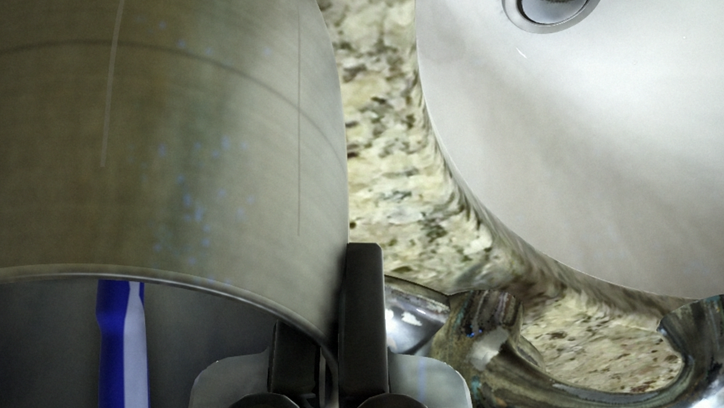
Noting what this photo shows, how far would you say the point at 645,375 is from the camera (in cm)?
43.2

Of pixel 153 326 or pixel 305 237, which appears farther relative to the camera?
pixel 153 326

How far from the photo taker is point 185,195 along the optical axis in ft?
0.345

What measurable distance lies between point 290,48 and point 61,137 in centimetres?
4.7

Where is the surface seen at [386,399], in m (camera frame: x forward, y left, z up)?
(0.103, -0.003, -0.026)

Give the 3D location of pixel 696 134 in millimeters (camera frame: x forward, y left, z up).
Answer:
(465, -201, 42)

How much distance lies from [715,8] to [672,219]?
0.396 ft

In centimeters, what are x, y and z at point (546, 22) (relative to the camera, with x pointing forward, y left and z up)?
(41.4, -9.9, 9.8)

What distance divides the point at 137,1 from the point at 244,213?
4.1 cm

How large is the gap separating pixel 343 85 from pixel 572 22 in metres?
0.229

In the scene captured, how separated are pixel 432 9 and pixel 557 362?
193mm

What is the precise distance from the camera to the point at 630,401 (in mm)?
277

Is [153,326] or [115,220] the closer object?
[115,220]

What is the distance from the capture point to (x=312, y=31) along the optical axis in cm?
15.0

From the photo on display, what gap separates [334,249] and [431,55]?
259 millimetres

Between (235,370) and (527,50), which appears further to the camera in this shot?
(527,50)

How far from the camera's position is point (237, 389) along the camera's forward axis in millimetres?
112

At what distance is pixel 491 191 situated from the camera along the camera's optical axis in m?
0.376

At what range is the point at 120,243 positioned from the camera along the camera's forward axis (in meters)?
0.098

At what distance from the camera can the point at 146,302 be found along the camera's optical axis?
0.181 metres

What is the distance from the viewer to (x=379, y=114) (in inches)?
9.66

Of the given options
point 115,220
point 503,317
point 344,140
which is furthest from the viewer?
point 503,317

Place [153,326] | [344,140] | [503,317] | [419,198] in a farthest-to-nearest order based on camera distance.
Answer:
[503,317]
[419,198]
[153,326]
[344,140]
